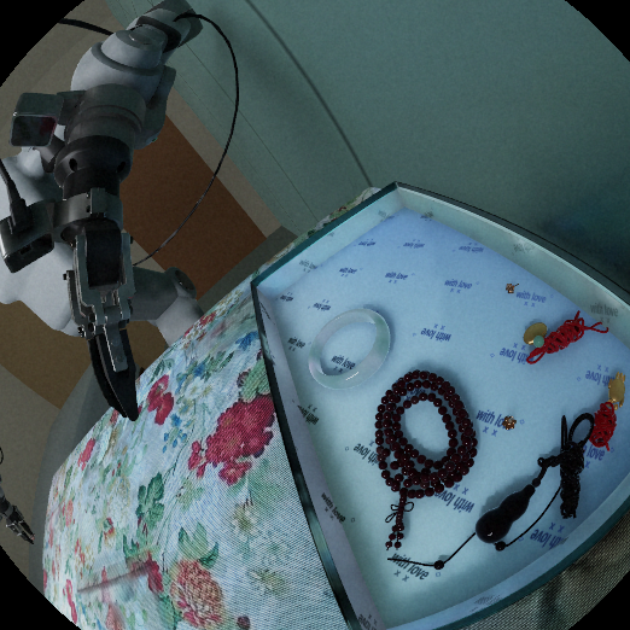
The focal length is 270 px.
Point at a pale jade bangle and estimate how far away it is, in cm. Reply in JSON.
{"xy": [371, 367], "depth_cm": 18.1}
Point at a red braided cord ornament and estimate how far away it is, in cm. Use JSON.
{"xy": [532, 332], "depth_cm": 13.4}
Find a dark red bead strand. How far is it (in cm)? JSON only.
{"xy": [464, 454], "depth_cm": 11.4}
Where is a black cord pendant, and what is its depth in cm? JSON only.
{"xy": [499, 528], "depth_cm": 7.9}
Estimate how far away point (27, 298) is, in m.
0.349
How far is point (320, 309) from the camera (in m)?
0.268
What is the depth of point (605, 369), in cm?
9.8
